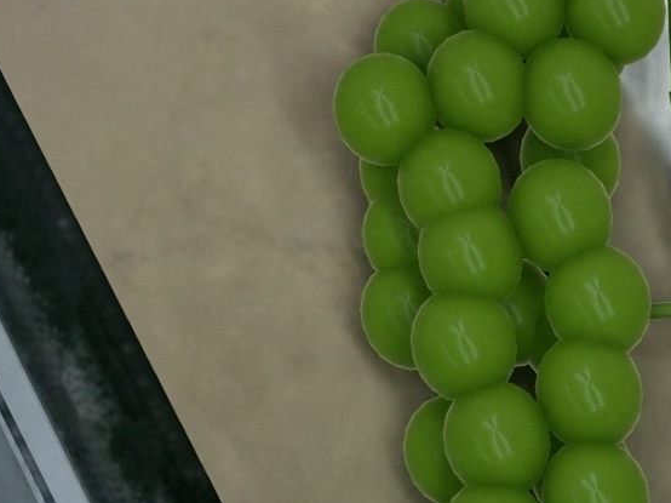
Camera-to-point at (532, 58) range? Roughly 0.477 m.
At what distance from the camera does the point at (485, 187) appear? Roughly 0.469 m.
What's the z-distance of the green grapes near (433, 314) from the camera? Roughly 0.464 m.
